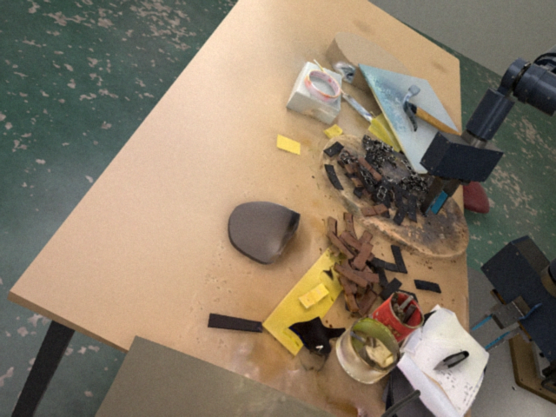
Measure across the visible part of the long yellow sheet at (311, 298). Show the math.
Actual size ~ 6.6 cm
Endpoints: (295, 285), (327, 311)
Size in pixels = sqrt((327 - 295)**2 + (311 - 285)**2) = 41 px
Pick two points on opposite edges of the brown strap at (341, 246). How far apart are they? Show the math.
Actual size ~ 6.3 cm
Endpoints: (328, 232), (352, 258)
Size in pixels = sqrt((352 - 328)**2 + (258 - 232)**2) = 35 px
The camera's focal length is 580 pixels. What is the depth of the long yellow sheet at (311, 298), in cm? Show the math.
Distance = focal length * actual size / size in pixels = 580 * 6.6 / 41 = 93.4 cm
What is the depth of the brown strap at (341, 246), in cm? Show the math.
Distance = focal length * actual size / size in pixels = 580 * 6.3 / 35 = 104.4 cm
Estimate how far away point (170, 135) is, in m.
1.022
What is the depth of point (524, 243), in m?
0.830
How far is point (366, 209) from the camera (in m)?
1.122
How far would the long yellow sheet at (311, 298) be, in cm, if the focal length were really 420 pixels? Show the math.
Distance = focal length * actual size / size in pixels = 420 * 6.6 / 41 = 67.6 cm
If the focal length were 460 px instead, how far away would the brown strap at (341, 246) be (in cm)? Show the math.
Distance = focal length * actual size / size in pixels = 460 * 6.3 / 35 = 82.8 cm
